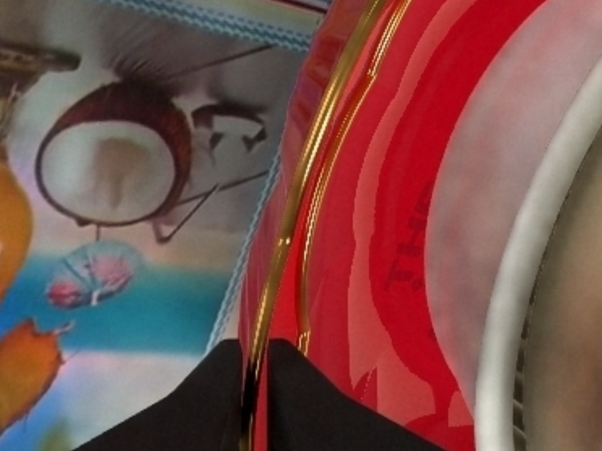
Q: Compute the depth of point (492, 404) in camera coordinates. Answer in cm.
A: Around 18.1 cm.
Q: how far is it point (138, 448) to the white bowl seen at (555, 120)
Answer in cm.
A: Around 9.1 cm.
Q: point (468, 193) further than 30 cm from cam
(yes/no)
A: No.
